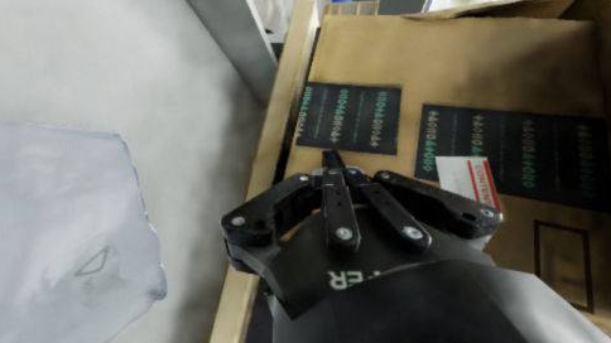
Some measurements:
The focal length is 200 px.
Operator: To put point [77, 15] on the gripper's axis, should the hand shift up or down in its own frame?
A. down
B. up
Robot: B
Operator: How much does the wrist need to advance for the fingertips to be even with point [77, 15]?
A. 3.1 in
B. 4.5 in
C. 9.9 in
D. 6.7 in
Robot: A
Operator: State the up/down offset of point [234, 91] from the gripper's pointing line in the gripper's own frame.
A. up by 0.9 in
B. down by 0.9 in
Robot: A
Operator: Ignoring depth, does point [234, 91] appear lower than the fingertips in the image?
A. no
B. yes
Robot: A
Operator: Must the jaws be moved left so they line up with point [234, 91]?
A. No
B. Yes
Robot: B
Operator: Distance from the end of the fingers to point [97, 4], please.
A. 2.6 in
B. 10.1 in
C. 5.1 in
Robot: B
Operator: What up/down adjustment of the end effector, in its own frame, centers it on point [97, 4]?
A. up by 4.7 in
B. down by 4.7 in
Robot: A
